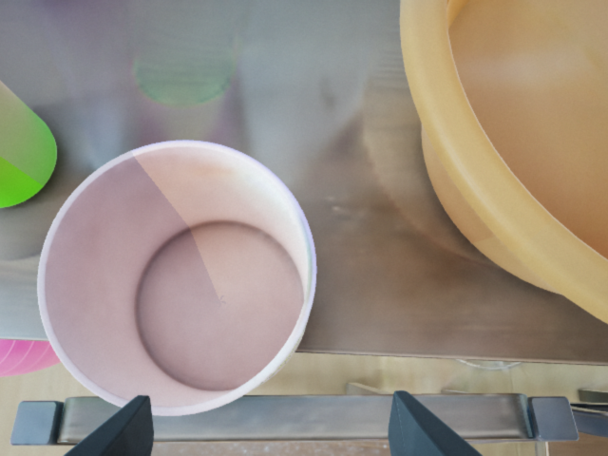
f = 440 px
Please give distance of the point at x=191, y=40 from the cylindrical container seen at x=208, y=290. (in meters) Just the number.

0.19

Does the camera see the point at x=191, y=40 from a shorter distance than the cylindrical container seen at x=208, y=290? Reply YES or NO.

NO.

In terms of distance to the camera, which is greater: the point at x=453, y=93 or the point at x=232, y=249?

point at x=232, y=249

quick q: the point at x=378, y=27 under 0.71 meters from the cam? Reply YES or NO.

YES.

